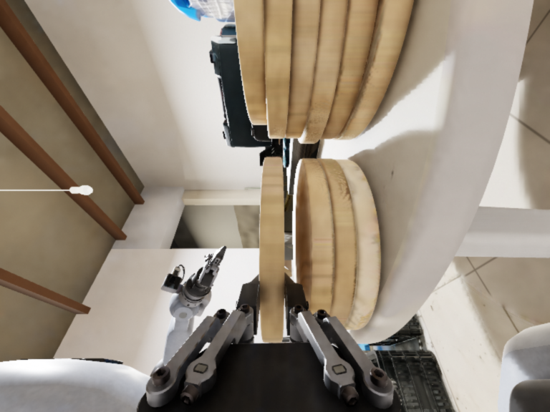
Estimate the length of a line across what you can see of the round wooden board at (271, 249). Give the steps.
Actual span ≈ 1.9 cm
Endpoints: (259, 249), (284, 249)
Span in pixels = 284 - 259 = 25 px
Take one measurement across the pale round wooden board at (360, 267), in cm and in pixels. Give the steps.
Actual span ≈ 15.9 cm
Endpoints: (356, 163), (363, 326)
Span in pixels = sqrt((363 - 356)^2 + (326 - 163)^2) = 163 px
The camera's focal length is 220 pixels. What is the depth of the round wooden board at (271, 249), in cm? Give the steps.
Distance = focal length * actual span / span in pixels = 220 * 1.9 / 25 = 16.7 cm
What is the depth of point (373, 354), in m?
1.140
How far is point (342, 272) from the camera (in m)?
0.186
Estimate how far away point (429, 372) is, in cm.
104.9
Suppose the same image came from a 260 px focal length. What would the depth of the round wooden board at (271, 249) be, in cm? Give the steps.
Distance = focal length * actual span / span in pixels = 260 * 1.9 / 25 = 19.8 cm
